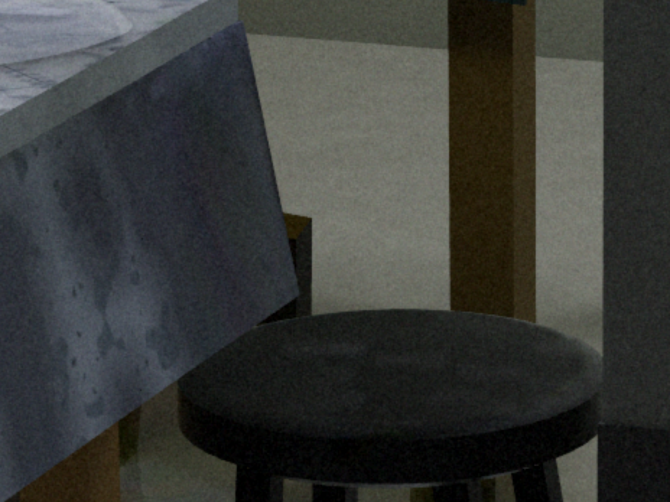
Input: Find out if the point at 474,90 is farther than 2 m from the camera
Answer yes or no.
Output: Yes.
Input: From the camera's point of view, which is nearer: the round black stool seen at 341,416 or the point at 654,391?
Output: The point at 654,391.
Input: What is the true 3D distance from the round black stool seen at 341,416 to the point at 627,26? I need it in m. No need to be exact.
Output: 0.6 m.
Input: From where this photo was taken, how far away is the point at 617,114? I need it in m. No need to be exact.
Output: 2.9 m.
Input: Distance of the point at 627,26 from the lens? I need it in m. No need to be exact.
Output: 2.9 m.
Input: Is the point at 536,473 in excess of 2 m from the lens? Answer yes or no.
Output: Yes.
